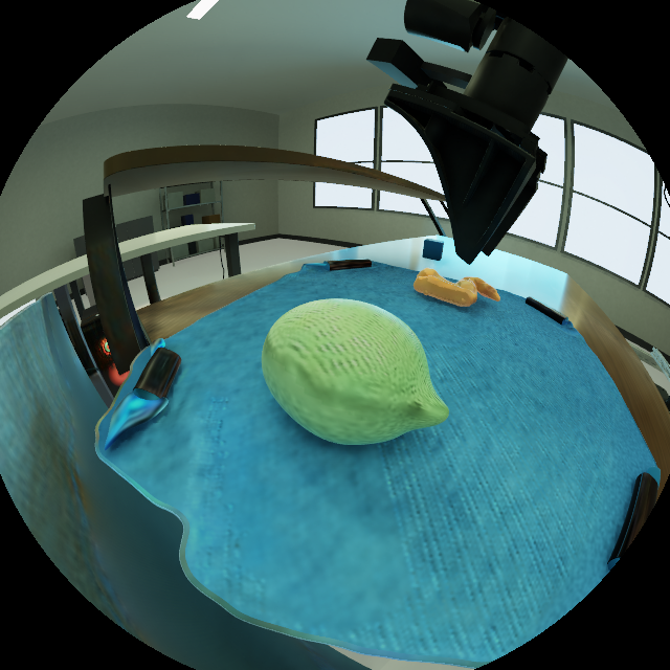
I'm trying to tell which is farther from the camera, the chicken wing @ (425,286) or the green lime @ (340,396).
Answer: The chicken wing is farther.
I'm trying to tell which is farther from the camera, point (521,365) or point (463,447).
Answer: Point (521,365) is farther.
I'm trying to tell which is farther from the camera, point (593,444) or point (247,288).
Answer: Point (247,288) is farther.
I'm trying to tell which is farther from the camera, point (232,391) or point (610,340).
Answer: Point (610,340) is farther.
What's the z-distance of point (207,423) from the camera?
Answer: Estimated at 0.079 metres.
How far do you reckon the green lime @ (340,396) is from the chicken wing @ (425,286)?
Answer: 0.163 metres or so.
